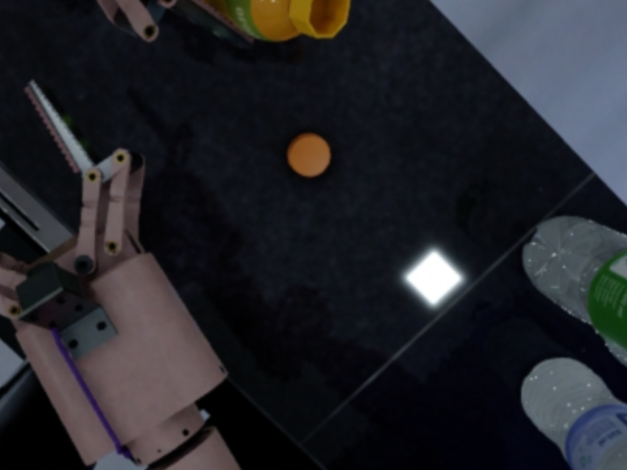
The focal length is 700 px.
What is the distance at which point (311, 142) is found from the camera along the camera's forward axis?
51.0 centimetres

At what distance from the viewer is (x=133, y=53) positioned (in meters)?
0.504

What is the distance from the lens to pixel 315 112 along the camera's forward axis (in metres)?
0.523

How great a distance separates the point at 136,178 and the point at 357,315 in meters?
0.236

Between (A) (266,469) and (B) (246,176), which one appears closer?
(B) (246,176)

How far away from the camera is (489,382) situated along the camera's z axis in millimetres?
577

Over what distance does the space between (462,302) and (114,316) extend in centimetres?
29.9

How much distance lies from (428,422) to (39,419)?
41.6 cm

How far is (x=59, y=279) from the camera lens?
0.331 metres

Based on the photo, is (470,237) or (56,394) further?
(470,237)

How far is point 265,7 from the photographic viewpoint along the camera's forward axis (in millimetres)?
329

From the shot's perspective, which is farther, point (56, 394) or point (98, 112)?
point (98, 112)

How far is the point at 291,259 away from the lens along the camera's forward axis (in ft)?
1.790

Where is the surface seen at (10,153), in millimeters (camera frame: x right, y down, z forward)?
(-233, -62, 513)

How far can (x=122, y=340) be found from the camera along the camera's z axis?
0.358 metres

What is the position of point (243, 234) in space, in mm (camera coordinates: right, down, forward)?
(-54, -1, 539)

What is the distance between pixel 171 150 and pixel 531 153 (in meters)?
0.272
